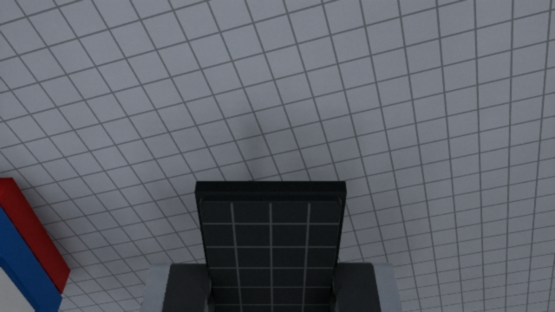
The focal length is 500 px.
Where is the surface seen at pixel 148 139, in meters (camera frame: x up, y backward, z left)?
(0.005, -0.136, 0.035)

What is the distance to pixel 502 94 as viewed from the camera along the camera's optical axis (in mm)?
126

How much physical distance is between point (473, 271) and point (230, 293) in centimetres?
9.9

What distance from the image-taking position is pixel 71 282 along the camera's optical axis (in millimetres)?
183

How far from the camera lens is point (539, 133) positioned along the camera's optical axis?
135mm

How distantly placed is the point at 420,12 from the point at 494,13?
0.017m

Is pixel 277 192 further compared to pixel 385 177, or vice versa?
pixel 385 177

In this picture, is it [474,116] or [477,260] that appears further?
[477,260]

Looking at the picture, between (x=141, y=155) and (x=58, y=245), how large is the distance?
0.179ft

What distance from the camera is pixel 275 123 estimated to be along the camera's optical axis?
5.22 inches

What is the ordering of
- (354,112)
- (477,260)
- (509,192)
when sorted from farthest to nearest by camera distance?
(477,260) > (509,192) > (354,112)

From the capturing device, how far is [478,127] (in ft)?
0.438

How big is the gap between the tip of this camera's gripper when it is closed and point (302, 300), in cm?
1.1

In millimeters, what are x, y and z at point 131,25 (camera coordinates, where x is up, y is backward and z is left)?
(30, -113, 33)

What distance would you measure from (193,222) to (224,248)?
5.0 cm

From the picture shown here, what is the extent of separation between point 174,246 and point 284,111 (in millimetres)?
68

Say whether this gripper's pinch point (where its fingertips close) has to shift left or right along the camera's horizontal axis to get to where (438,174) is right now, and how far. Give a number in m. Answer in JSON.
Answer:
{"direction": "right", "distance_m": 0.048}

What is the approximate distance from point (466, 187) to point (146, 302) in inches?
3.81

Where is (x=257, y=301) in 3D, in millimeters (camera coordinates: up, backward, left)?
(-37, -127, 5)

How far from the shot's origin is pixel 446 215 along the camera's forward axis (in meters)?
0.158

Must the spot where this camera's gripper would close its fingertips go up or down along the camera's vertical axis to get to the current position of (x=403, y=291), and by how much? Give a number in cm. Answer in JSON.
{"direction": "down", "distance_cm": 2.1}

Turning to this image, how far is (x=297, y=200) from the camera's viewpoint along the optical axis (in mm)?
103

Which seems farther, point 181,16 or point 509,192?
point 509,192

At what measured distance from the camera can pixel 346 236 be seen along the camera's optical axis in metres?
0.165

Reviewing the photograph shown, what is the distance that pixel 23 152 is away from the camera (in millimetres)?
139

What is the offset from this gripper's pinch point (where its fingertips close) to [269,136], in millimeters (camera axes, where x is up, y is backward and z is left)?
(36, -5, 1)

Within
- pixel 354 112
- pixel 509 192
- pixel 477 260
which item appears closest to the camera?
pixel 354 112
